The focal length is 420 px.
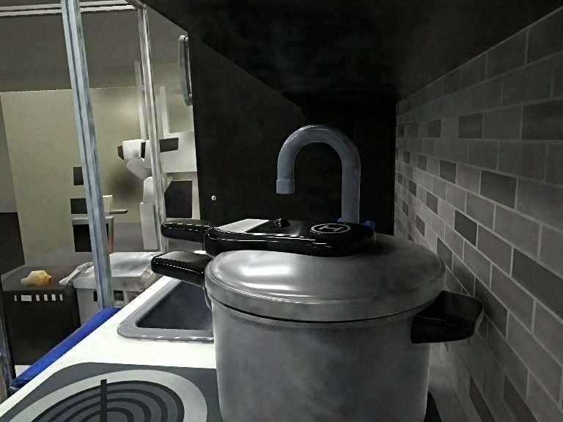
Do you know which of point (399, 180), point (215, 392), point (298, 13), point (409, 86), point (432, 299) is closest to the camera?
point (298, 13)

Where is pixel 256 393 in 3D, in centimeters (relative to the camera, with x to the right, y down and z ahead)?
(-1.2, 8.7, 19.7)

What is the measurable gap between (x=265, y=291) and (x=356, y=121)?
414mm

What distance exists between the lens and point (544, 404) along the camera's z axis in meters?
0.146

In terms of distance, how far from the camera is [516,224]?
168 mm

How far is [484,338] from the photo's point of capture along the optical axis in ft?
0.677

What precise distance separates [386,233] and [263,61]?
0.408 m

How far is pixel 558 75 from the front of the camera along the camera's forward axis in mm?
135

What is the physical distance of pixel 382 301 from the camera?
17.7 centimetres

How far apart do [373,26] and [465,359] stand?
0.190 m

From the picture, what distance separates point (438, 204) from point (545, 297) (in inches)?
6.48

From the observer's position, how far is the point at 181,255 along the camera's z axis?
30.4cm

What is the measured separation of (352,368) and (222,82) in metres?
0.470

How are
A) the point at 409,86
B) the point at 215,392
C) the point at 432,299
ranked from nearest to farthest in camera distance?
1. the point at 432,299
2. the point at 215,392
3. the point at 409,86

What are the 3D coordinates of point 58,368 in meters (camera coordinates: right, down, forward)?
(-0.163, 0.115, 0.304)

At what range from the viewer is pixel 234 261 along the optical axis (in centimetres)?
21.9

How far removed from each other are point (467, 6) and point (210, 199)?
501mm

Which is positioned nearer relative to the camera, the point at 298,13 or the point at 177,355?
the point at 298,13

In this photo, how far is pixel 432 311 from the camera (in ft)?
0.634

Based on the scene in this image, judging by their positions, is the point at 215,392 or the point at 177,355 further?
the point at 177,355

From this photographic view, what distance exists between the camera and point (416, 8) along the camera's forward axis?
130mm

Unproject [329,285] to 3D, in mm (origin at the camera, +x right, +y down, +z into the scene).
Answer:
(21, 33, 182)

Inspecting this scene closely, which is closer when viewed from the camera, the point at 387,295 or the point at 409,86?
the point at 387,295
